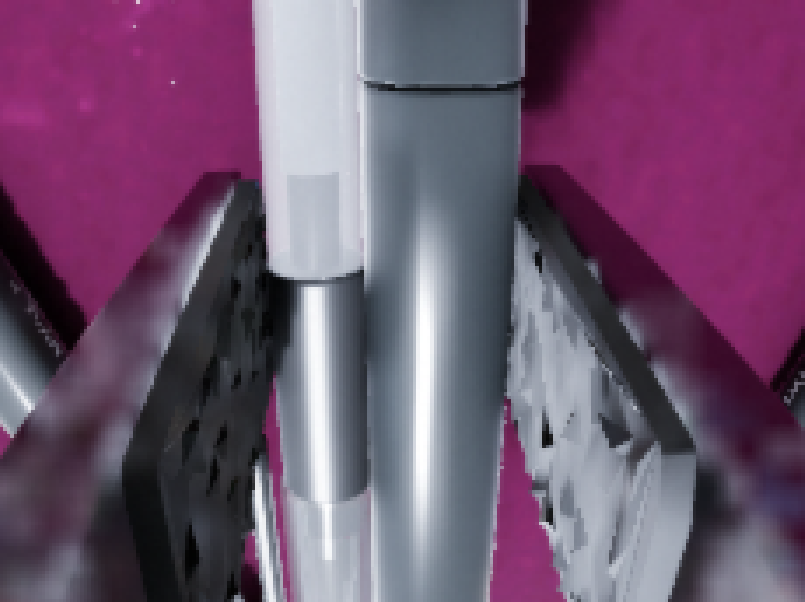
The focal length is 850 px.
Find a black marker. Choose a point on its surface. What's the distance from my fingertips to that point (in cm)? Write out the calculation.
Where the fingertips would meet: at (384, 271), depth ≈ 9.1 cm
Black marker: at (463, 78), depth ≈ 6.6 cm
Forward = object depth - fingertip depth = 6.6 - 9.1 = -2.5 cm
Right of the fingertips ≈ 0.6 cm
Down from the fingertips ≈ -1.2 cm
Total distance = √(forward² + right² + down²) = √((-2.5)² + 0.6² + (-1.2)²) = 2.8 cm
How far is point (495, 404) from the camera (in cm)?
8.5
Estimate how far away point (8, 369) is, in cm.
12.0
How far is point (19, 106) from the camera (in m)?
0.113
